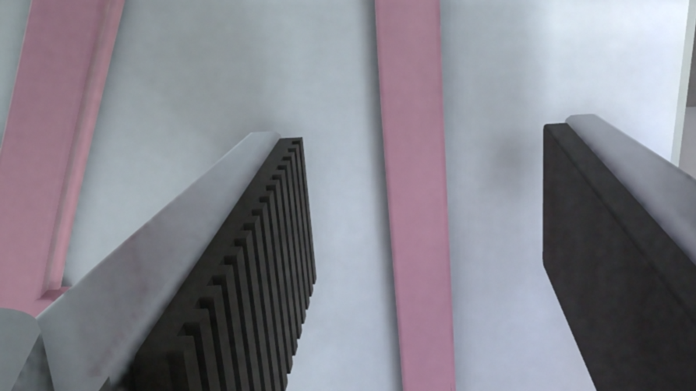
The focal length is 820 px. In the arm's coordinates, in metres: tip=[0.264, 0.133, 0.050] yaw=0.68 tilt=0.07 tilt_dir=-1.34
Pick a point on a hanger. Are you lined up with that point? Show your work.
Hanger: at (416, 304)
Where the gripper would land: (426, 168)
Gap right in the picture ≈ -0.002 m
Gap up in the picture ≈ -0.024 m
Picture right, in the arm's axes = (cos(yaw), sin(yaw)) = (cos(0.68), sin(0.68)) = (0.778, 0.629)
Picture up, in the arm's axes = (-sin(yaw), cos(yaw)) = (-0.629, 0.778)
Move = gap right × picture right + gap up × picture up = -0.002 × (0.778, 0.629) + (-0.024) × (-0.629, 0.778) = (0.014, -0.020) m
New position = tip + move = (0.264, 0.133) + (0.014, -0.020) = (0.278, 0.113) m
Distance to move = √(0.014² + (-0.020)²) = 0.024 m
Lined up (within 0.02 m)? 0.024 ≥ 0.02, so no
